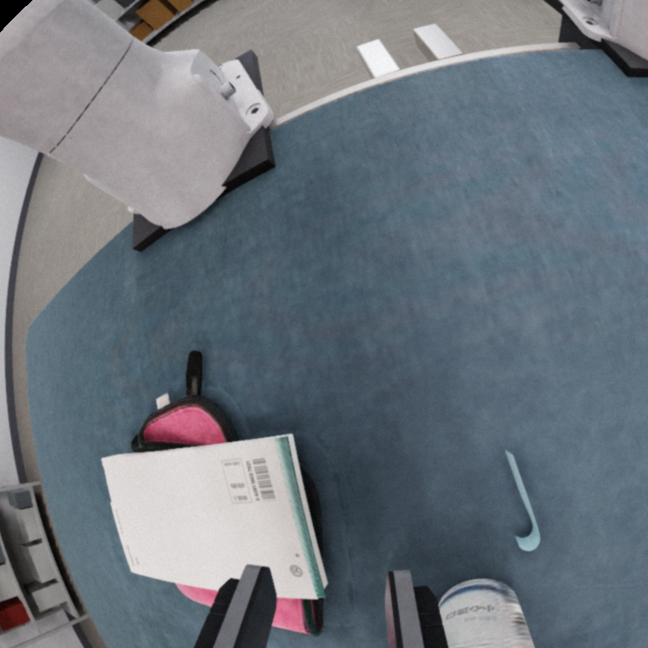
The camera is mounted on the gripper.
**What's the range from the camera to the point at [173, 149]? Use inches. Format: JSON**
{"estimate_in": 8.7}

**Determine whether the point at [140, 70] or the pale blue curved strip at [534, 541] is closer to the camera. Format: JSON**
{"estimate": "pale blue curved strip at [534, 541]"}

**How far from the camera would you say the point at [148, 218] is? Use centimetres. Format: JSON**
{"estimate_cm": 28.9}

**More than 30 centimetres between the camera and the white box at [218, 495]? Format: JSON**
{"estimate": false}

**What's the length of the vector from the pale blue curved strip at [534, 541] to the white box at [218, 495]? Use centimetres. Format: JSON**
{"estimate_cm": 20.2}

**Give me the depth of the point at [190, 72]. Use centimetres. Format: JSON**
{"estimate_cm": 19.9}

